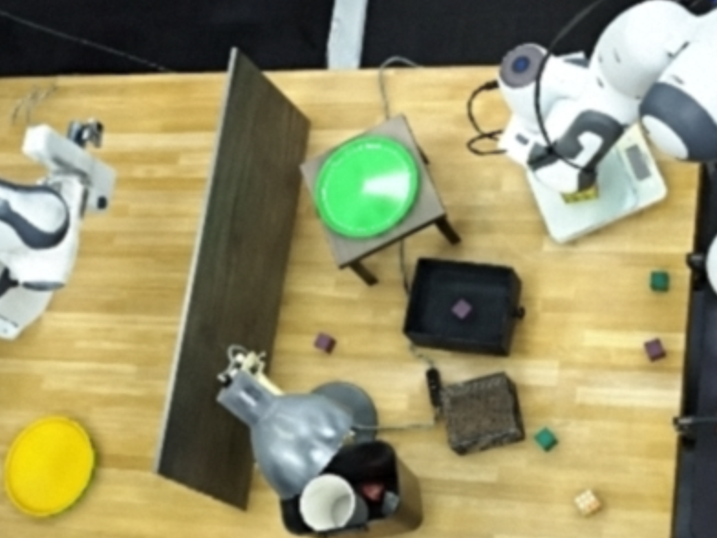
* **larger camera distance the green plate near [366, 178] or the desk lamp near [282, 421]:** green plate
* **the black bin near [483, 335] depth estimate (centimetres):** 245
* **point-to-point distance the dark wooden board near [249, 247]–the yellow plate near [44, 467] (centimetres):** 55
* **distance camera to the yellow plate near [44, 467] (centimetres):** 264
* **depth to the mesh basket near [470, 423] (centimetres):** 235
